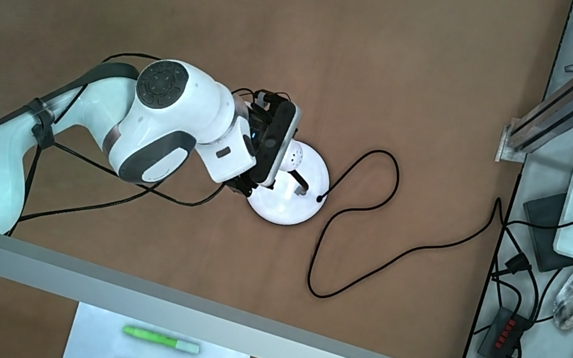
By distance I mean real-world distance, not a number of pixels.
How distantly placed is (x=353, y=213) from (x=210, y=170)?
58.4 centimetres

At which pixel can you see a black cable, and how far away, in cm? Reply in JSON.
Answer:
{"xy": [453, 244], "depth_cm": 293.7}

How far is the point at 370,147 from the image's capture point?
2985mm

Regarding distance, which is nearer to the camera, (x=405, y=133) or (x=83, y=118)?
(x=83, y=118)

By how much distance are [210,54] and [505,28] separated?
0.496 m

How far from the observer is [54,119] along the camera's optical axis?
2393mm

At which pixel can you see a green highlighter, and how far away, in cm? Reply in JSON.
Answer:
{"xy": [142, 333], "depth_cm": 294.5}

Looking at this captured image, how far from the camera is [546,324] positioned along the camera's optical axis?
297.7cm

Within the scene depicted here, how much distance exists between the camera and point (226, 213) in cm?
297.6

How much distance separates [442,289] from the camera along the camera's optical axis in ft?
9.746

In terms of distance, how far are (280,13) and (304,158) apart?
0.250 meters

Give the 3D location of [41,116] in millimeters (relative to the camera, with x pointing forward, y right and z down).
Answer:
(2375, -324, -82)

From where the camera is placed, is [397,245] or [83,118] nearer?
[83,118]

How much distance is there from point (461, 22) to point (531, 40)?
120 mm

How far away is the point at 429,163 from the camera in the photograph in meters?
2.984

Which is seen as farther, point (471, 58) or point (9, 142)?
point (471, 58)

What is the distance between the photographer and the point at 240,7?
299.8 cm

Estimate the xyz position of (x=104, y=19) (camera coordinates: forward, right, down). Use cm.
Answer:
(299.5, -30.3, -26.7)

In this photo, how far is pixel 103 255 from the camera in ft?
9.741
